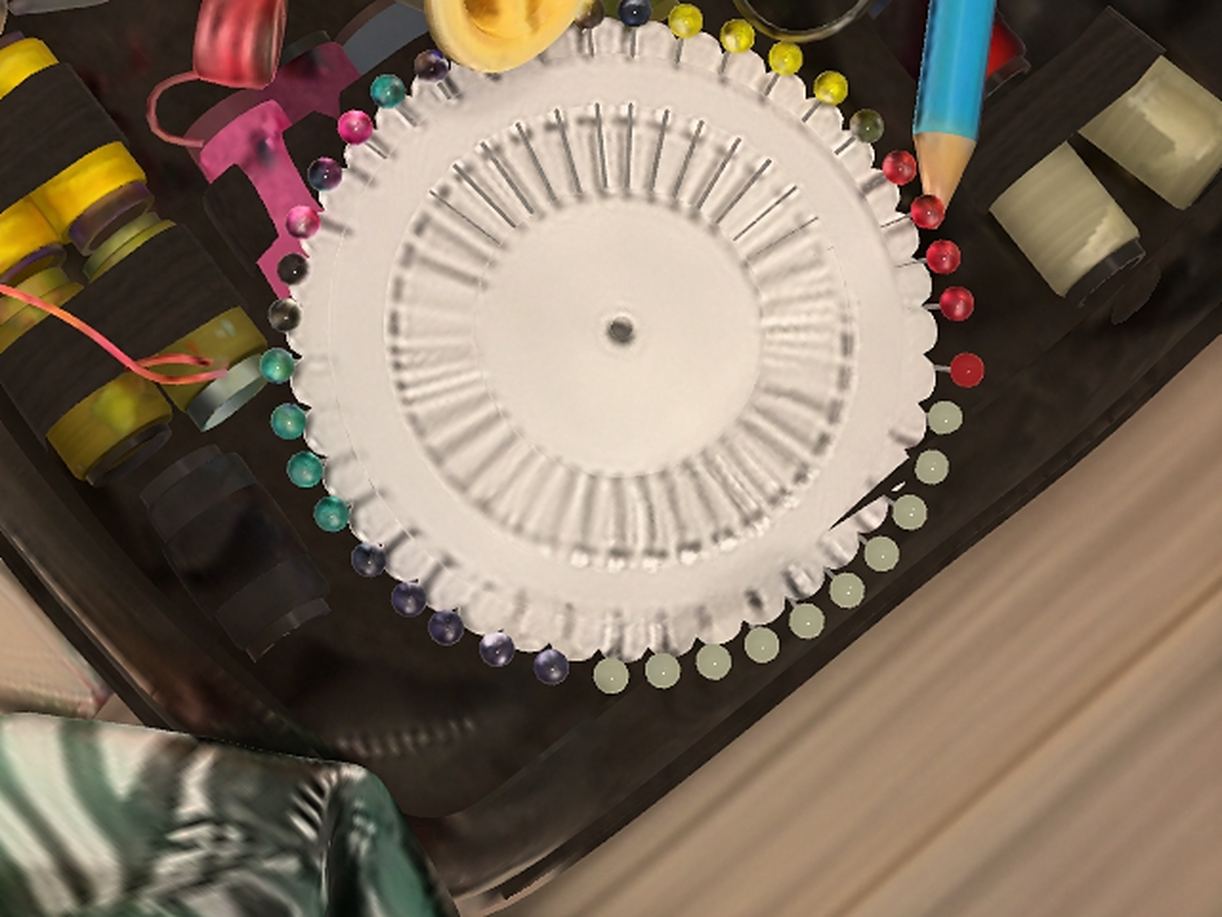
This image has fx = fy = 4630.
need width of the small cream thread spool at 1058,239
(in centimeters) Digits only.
1.7
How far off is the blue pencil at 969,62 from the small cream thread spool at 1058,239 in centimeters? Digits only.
2.5
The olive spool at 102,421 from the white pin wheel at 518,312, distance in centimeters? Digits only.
5.2
